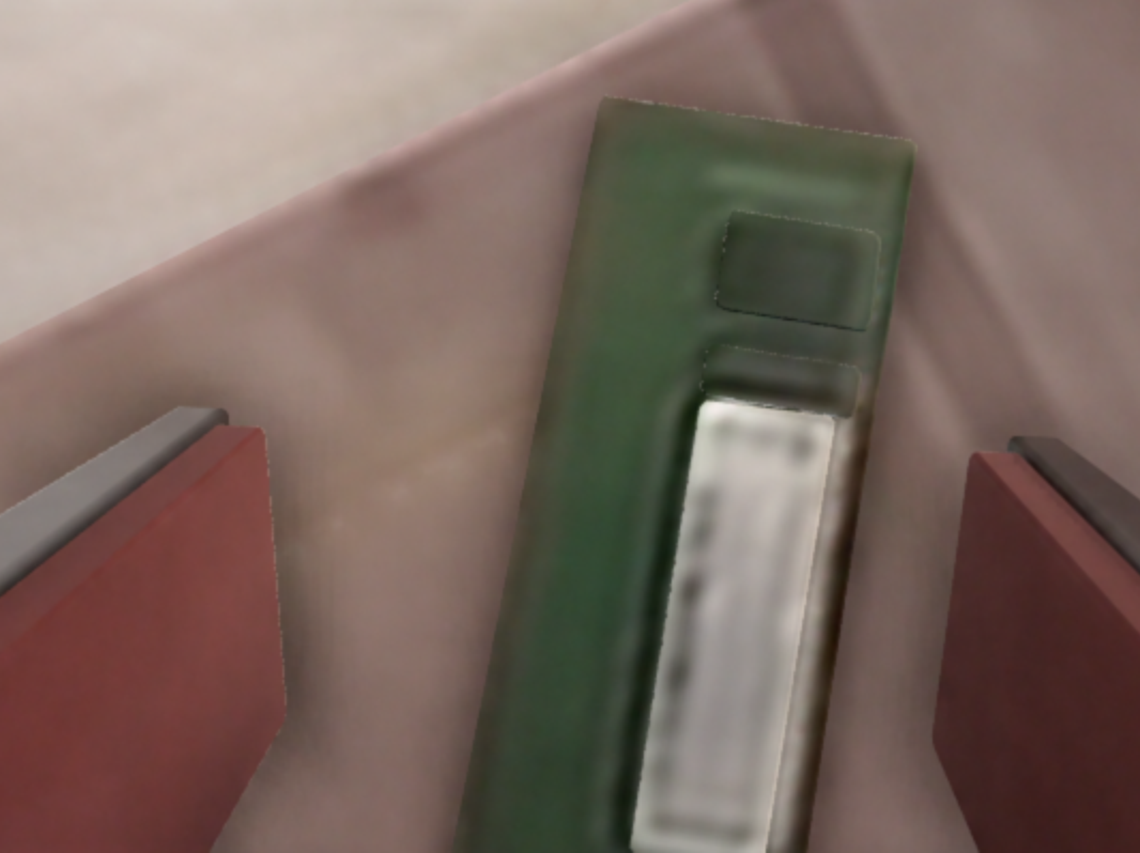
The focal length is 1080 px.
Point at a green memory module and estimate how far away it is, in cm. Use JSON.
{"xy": [715, 665], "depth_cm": 9.3}
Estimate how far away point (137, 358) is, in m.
0.097
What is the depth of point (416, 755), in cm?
9.4
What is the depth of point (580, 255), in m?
0.097
